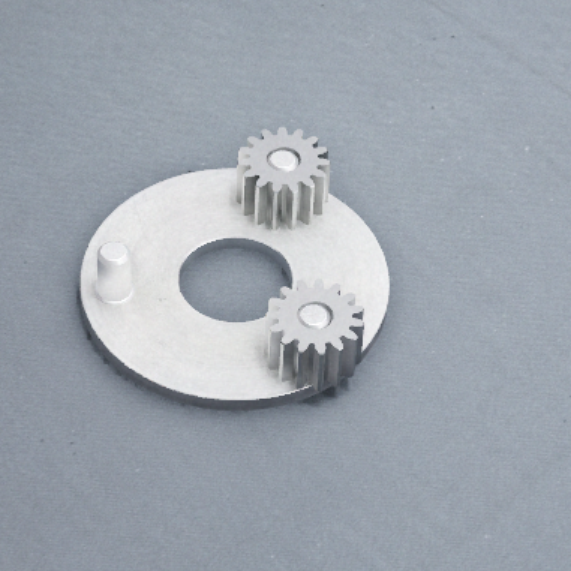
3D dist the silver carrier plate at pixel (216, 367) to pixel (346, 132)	0.165m
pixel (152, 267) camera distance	1.033m
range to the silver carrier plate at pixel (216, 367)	0.997m
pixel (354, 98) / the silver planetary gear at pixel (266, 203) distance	0.103m
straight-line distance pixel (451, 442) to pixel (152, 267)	0.158m
